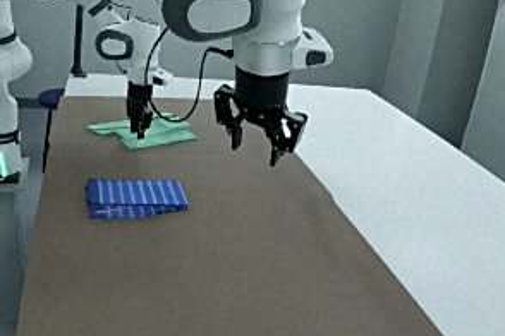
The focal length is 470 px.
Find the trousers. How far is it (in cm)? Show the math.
Position in the image: (103, 199)
Edge pixels: (85, 198), (185, 198)
Size in pixels = 185 - 85 = 100 px
Real size ≈ 24.1 cm
Depth = focal length · real size / size in pixels = 470 · 24.1 / 100 = 113.3 cm
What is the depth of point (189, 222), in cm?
107.1
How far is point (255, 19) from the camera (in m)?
0.510
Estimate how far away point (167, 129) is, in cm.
152.5
